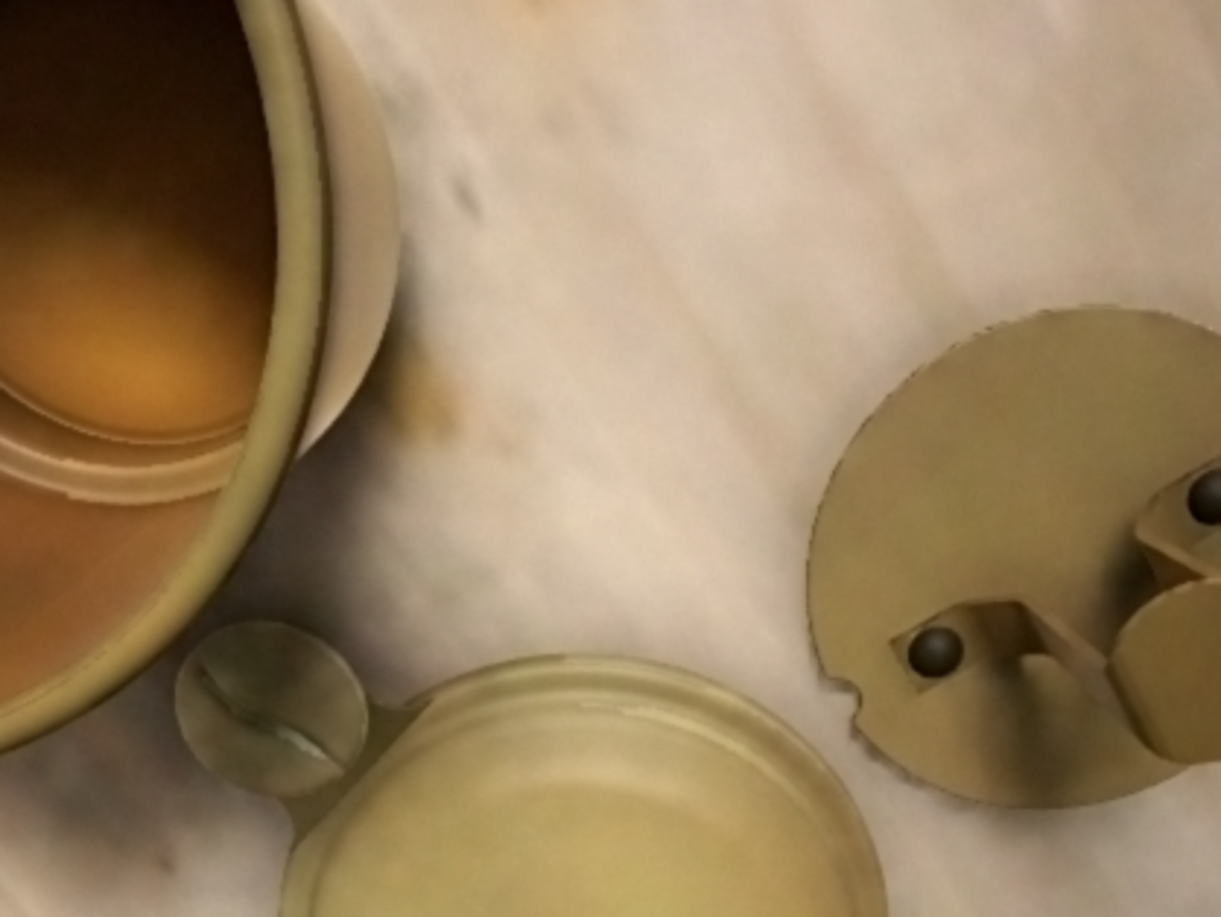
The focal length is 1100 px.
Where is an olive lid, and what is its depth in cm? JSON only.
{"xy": [1120, 565], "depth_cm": 12.2}
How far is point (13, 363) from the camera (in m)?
0.118
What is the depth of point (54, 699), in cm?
6.5
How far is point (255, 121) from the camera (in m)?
0.111
